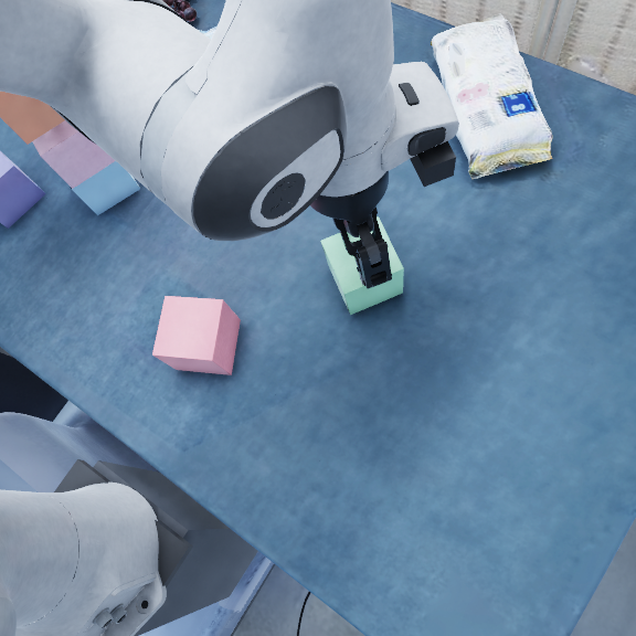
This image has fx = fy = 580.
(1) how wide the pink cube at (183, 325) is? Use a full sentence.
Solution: The real width of the pink cube at (183, 325) is roughly 0.096 metres.
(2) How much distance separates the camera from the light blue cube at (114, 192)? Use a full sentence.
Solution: Judging by eye, the light blue cube at (114, 192) is 0.776 metres from the camera.
